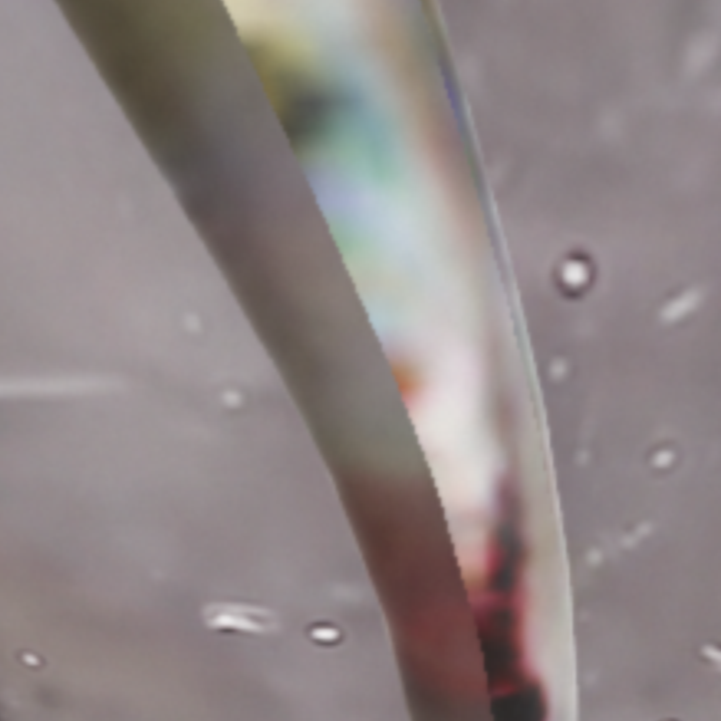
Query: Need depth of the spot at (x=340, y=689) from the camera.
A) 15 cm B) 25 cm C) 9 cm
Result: A
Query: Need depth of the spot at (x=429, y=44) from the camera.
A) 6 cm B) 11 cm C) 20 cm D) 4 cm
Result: D
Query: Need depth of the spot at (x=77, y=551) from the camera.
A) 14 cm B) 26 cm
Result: A
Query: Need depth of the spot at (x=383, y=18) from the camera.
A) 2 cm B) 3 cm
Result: B
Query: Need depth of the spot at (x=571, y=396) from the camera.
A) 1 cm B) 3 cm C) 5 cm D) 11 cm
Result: D
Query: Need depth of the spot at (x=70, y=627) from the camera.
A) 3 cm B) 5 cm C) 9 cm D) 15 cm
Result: D
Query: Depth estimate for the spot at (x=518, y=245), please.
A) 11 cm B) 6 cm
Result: A
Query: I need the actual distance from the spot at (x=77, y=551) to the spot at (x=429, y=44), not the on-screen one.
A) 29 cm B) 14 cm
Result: B
